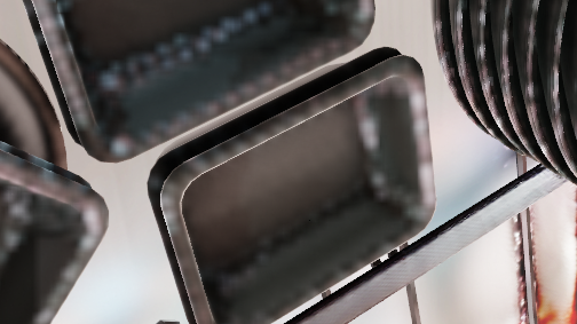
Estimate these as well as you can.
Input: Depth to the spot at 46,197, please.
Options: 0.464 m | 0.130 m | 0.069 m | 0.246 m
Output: 0.246 m
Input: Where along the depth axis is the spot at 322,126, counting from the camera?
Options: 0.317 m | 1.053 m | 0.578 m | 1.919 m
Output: 0.317 m
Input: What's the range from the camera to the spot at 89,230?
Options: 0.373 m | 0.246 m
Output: 0.246 m
